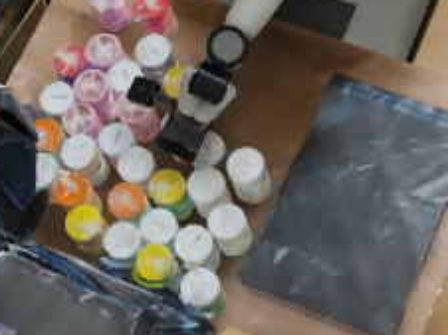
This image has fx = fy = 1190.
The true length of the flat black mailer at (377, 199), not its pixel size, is 0.40 meters.
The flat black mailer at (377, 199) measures 0.26 meters across.
